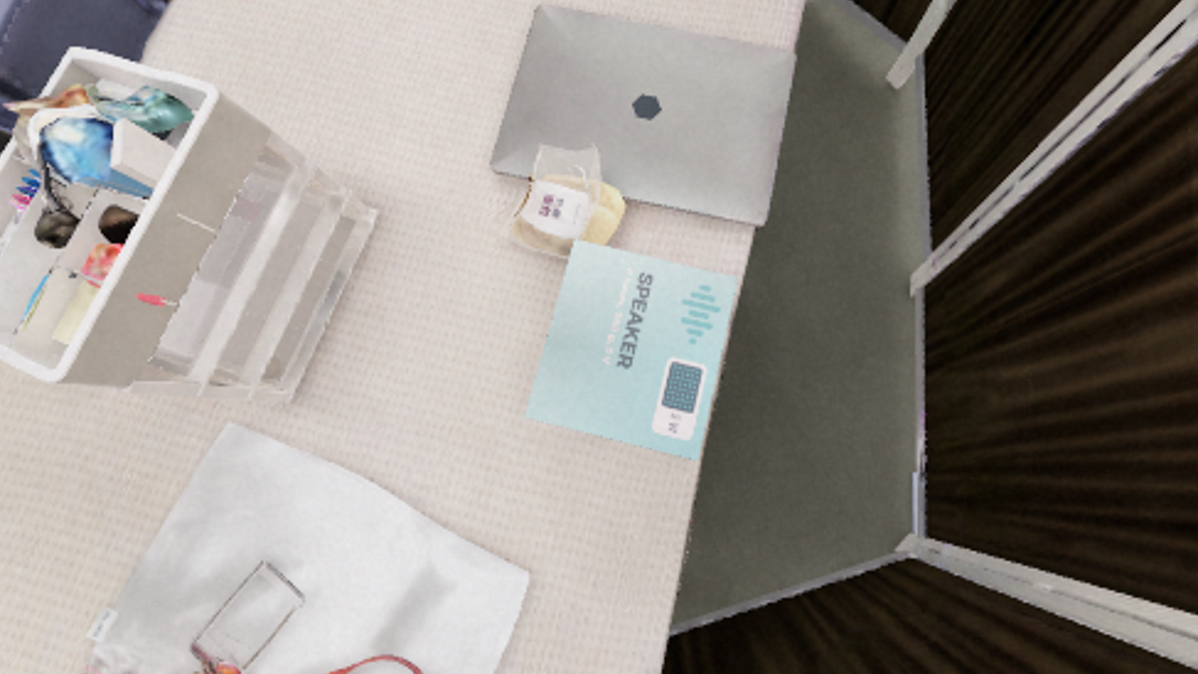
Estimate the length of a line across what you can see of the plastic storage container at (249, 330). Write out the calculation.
Physical size ≈ 20.9 cm
Edge pixels: (84, 385), (223, 91)
Size in the image = √((223 − 84)² + (385 − 91)²) = 325 px
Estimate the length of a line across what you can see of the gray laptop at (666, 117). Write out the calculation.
Physical size ≈ 29.9 cm
Edge pixels: (511, 86), (782, 140)
Size in the image = √((782 − 511)² + (140 − 86)²) = 276 px
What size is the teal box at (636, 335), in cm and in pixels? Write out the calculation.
Physical size ≈ 16.0 cm
Edge pixels: (610, 440), (656, 258)
Size in the image = √((656 − 610)² + (440 − 258)²) = 188 px
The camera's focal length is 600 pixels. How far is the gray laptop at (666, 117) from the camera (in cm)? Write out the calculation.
Distance from the camera = focal length × physical size / size in the image = 600 × 29.9 / 276 = 65.0 cm
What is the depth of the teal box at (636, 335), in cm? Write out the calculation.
Distance from the camera = focal length × physical size / size in the image = 600 × 16.0 / 188 = 51.1 cm
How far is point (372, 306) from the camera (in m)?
0.62
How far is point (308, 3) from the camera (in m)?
0.70
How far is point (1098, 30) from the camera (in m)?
0.67
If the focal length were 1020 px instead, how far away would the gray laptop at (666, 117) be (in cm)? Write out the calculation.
Distance from the camera = focal length × physical size / size in the image = 1020 × 29.9 / 276 = 110.5 cm
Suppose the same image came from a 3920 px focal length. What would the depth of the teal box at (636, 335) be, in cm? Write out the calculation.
Distance from the camera = focal length × physical size / size in the image = 3920 × 16.0 / 188 = 333.6 cm
